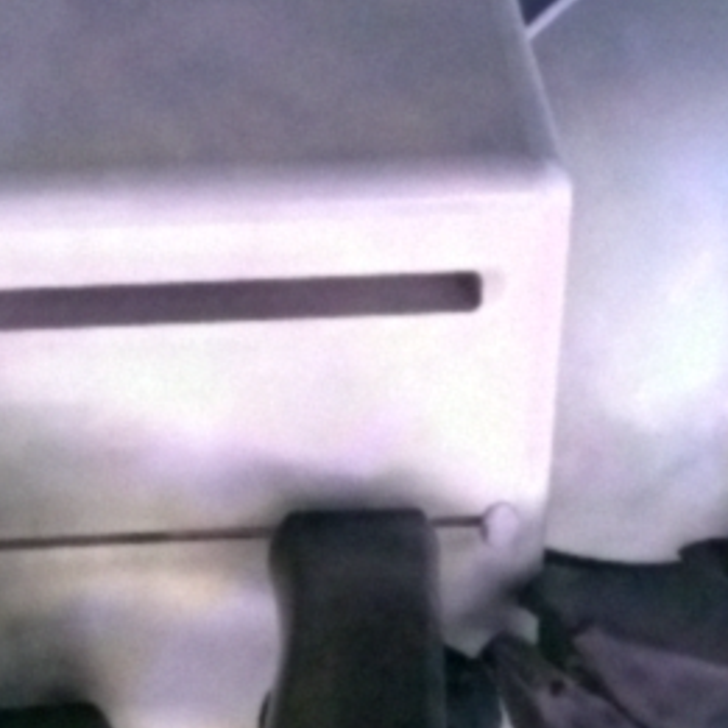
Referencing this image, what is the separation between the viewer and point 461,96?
141 millimetres

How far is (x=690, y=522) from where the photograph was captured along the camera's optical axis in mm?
301

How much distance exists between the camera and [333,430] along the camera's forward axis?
0.141m

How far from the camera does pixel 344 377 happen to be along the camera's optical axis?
13.8 centimetres

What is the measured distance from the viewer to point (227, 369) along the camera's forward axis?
0.449ft

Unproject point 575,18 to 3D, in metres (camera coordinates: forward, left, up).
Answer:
(0.292, -0.037, 0.060)

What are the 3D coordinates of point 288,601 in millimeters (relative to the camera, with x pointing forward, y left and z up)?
(137, 6, -20)

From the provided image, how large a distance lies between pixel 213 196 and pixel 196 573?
38 millimetres

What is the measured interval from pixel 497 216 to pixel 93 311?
0.034m

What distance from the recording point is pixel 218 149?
133 mm

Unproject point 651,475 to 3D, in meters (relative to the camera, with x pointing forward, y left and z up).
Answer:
(0.289, -0.051, -0.020)

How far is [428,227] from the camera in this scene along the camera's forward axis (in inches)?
5.15

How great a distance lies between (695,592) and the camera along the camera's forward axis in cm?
15.9

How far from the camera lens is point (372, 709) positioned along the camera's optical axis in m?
0.126
